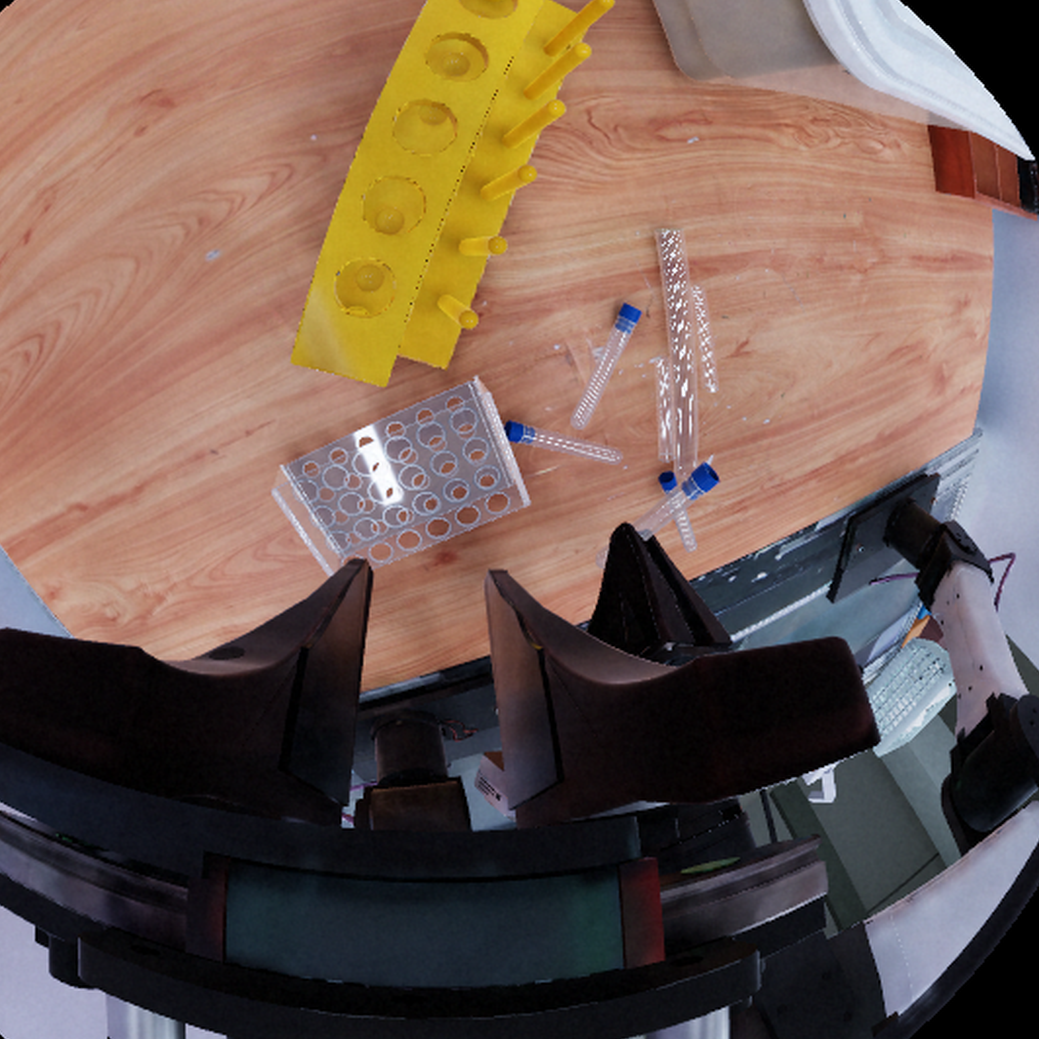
Query: Tell me the distance from the viewpoint to the clear plastic test tube rack at (291, 495). [centimetres] Return JSON.
Result: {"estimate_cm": 25.2}
Query: Which sits closer to the camera, the large clear test tube at (680, 366) or the yellow test tube rack at (432, 170), in this frame? Return JSON.
Result: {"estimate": "yellow test tube rack"}
Query: So how long's the clear plastic test tube rack at (291, 495), in centimetres? Return JSON.
Result: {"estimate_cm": 13.2}
Query: farther from camera: the capped test tube at (676, 500) or the small clear test tube at (700, 315)? Return JSON.
Result: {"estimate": "small clear test tube"}
Query: 6 centimetres wide hole, the clear plastic test tube rack at (291, 495) pass or not
Return JSON.
Result: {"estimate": false}
